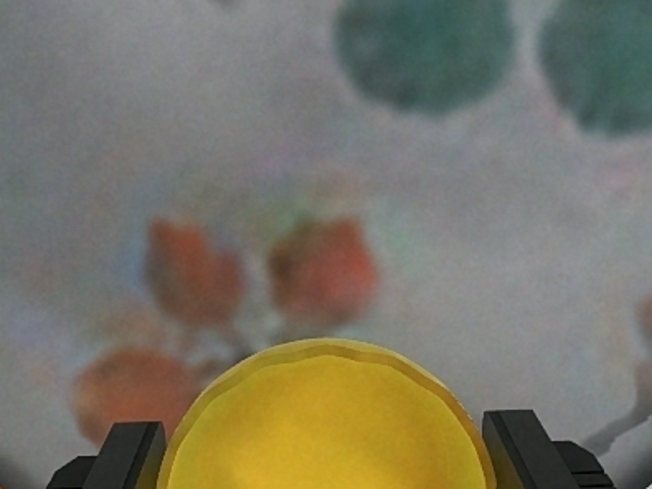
Operator: State how much farther from the camera point (491, 286) is than the yellow scalloped bowl at (337, 478).
Robot: approx. 6.0 cm
Operator: Can you tell how far point (170, 266) is from the camera?
Robot: approx. 22.0 cm
Operator: What's the depth to point (357, 289)?
Robot: approx. 22.1 cm
Operator: Along the viewing direction, how far away is point (43, 5)?
Robot: approx. 20.9 cm
Operator: camera to point (441, 298) distance pls
Robot: approx. 22.1 cm
Operator: What's the distance from my viewpoint to point (263, 192)?
Robot: approx. 21.7 cm
Operator: what depth is point (251, 212) at
Robot: approx. 21.8 cm
